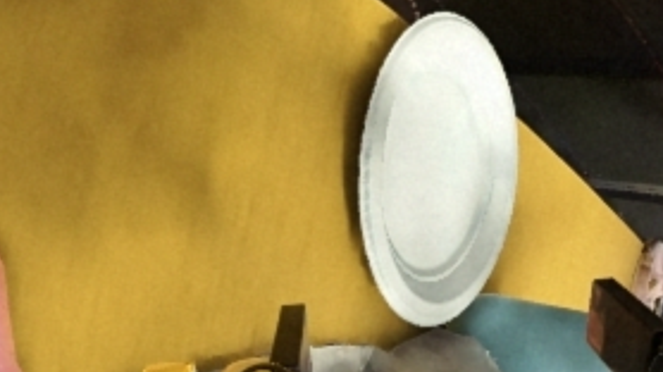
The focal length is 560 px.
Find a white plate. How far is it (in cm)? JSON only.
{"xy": [420, 244], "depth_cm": 30.5}
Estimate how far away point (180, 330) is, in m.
0.19
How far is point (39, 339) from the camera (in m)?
0.15
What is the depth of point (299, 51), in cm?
21.8
